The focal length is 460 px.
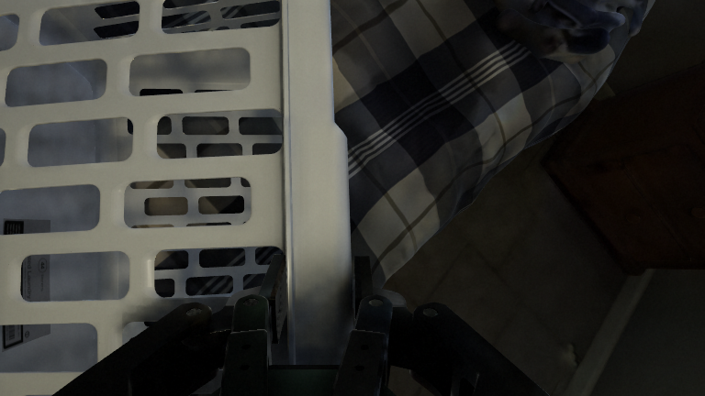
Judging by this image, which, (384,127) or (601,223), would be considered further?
(601,223)

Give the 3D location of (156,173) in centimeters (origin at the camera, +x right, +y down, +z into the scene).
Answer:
(-9.4, -1.2, 22.0)

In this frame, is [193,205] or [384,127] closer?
[193,205]

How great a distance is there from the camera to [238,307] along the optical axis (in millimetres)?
158

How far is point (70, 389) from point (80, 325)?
1.296 ft

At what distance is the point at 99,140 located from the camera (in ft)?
1.709

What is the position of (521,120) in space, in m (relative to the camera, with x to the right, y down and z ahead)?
(0.331, -0.152, 0.892)

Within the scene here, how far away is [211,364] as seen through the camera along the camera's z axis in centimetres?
15.8

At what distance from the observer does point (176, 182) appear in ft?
1.825

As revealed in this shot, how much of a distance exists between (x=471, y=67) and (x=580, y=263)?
1286 mm

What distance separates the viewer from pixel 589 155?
62.29 inches

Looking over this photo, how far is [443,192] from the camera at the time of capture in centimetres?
81.4

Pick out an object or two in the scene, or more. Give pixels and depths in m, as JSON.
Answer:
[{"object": "nightstand drawer", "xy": [609, 180], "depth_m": 1.590}]

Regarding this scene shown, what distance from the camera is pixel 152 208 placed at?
0.586 m

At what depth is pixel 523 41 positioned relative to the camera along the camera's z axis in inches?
33.72

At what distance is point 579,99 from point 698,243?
3.130ft

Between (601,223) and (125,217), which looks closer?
(125,217)

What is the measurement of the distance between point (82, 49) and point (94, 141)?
0.294m
